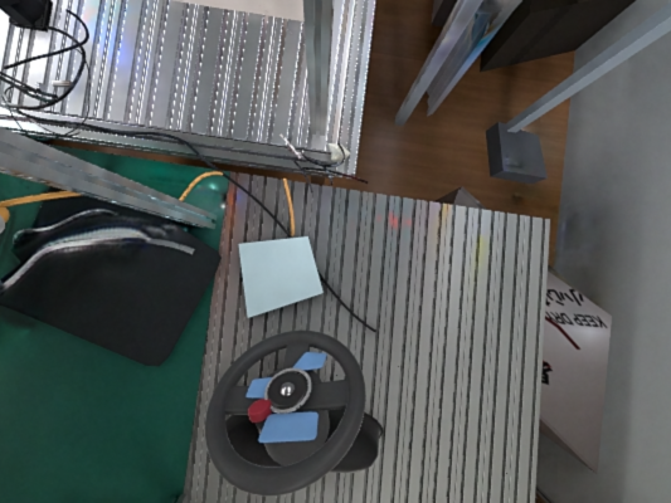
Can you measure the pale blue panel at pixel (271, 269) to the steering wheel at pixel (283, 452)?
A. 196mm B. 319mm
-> B
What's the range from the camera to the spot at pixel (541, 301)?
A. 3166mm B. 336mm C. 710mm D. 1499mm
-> C
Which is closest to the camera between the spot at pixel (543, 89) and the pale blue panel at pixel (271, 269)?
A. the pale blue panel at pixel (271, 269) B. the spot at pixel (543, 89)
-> A
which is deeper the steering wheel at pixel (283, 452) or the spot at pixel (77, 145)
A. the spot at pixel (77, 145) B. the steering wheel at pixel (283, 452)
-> A
